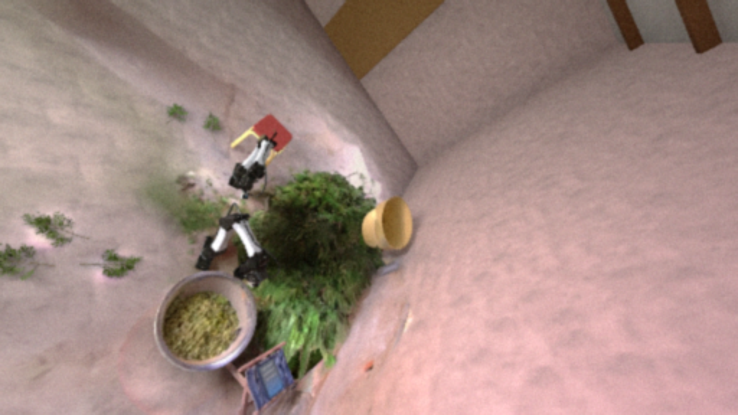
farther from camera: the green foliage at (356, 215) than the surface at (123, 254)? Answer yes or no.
Yes.
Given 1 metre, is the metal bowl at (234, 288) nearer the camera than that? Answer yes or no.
No.
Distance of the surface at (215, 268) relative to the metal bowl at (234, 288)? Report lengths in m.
0.19 metres.
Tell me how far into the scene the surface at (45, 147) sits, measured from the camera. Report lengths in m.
1.31 metres.
